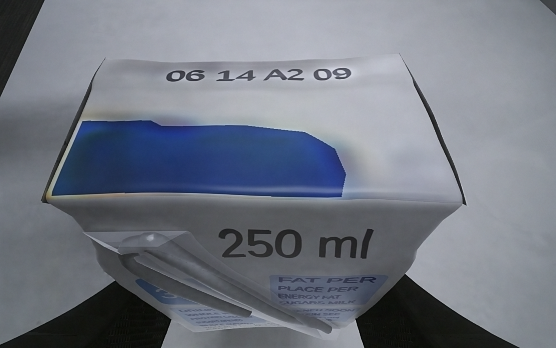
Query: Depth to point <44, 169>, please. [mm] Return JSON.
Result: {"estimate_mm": 260}
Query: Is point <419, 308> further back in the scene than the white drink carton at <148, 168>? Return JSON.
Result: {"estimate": true}
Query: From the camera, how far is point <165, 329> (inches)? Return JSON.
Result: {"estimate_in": 4.3}
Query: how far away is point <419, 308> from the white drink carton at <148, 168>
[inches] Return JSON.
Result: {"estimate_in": 2.7}
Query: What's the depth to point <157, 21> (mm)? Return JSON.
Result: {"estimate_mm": 375}
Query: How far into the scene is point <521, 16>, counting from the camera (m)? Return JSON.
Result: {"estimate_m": 0.393}
